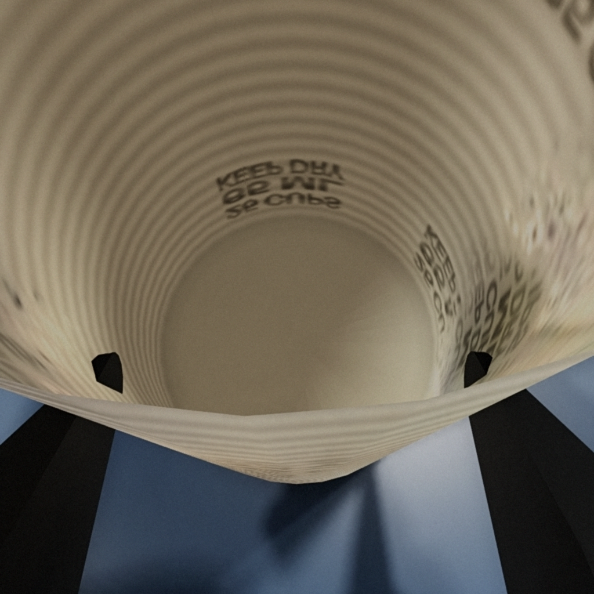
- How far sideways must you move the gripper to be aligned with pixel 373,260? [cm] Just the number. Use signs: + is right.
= 1.6
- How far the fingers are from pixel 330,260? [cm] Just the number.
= 5.8
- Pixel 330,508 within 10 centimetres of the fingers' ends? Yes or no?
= yes
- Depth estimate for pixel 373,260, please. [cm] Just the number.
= 13.8
